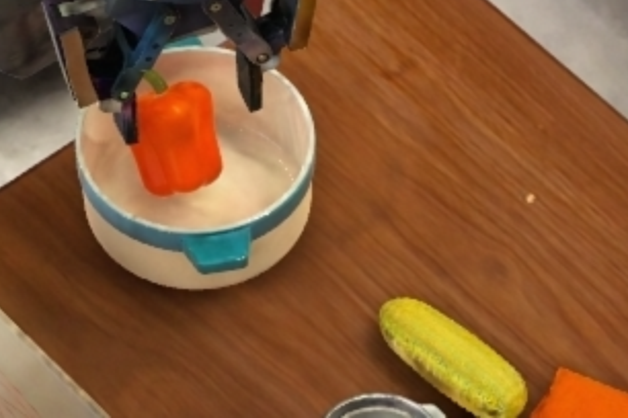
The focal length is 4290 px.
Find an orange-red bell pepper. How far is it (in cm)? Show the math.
Pixel: (173, 128)
Edge pixels: (163, 77), (182, 192)
Size in the image = √((182 - 163)² + (192 - 77)²) = 117 px
True size ≈ 6.2 cm
Depth = focal length · true size / size in the image = 4290 · 6.2 / 117 = 227.3 cm
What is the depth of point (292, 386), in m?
2.203
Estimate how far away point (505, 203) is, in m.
2.270
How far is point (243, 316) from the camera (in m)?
2.235
